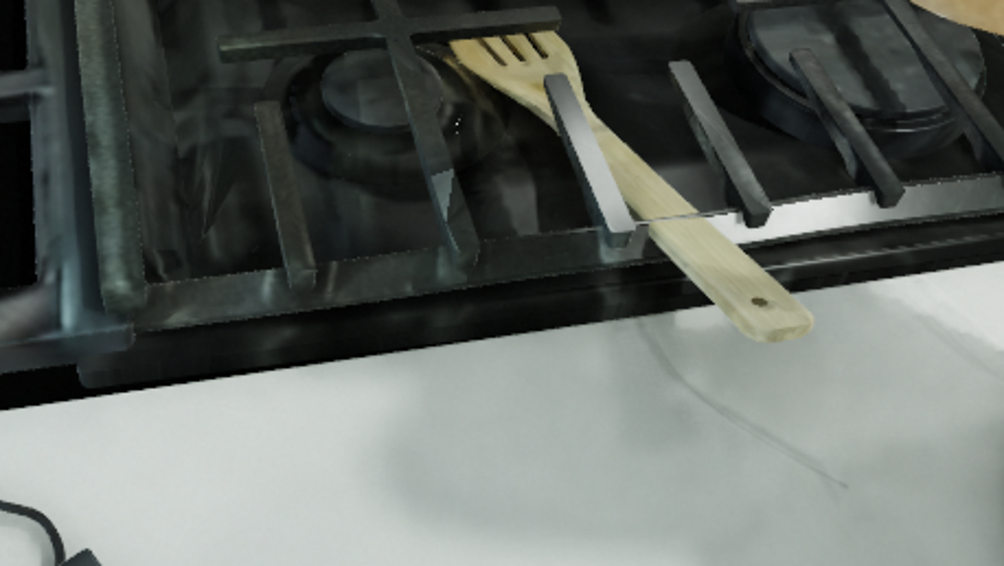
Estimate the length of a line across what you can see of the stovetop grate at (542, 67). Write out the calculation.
Physical size ≈ 37.3 cm
Edges: (83, 110), (929, 32)
Size in the image = √((929 − 83)² + (110 − 32)²) = 850 px
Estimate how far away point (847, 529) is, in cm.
41.1
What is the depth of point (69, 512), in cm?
40.0
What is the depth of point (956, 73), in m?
0.52
